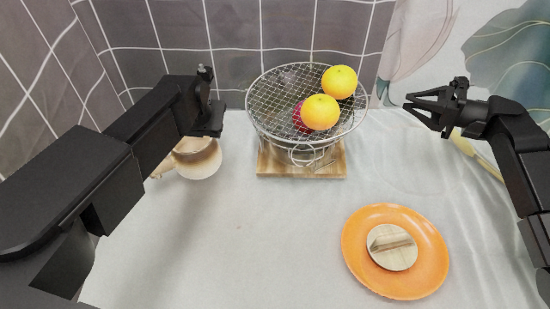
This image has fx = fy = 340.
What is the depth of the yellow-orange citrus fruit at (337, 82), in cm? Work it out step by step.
Physical size ~ 7.2 cm
Opposite edges: (321, 82), (357, 82)
Apparent size = 357 - 321 = 36 px
Distance from the camera = focal length * physical size / apparent size = 340 * 7.2 / 36 = 68.0 cm
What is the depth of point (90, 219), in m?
0.387
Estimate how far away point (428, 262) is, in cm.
64.1
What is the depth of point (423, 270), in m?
0.631
